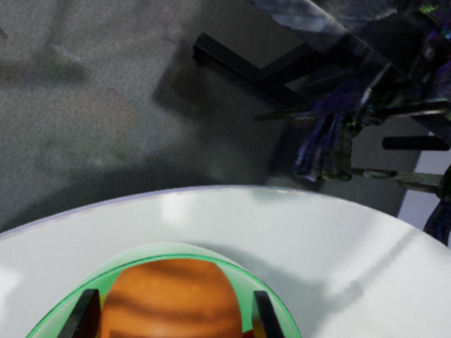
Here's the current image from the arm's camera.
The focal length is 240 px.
In this wrist-cam shot, is pixel (x=290, y=254) right of the fingers? Yes or no?
Yes

In this wrist-cam shot, is pixel (x=321, y=292) right of the fingers? Yes or no?
Yes

Along the tool's up/down axis, how far is pixel (x=321, y=292) from the gripper's pointing line? No need to be exact.
Down: 0.08 m

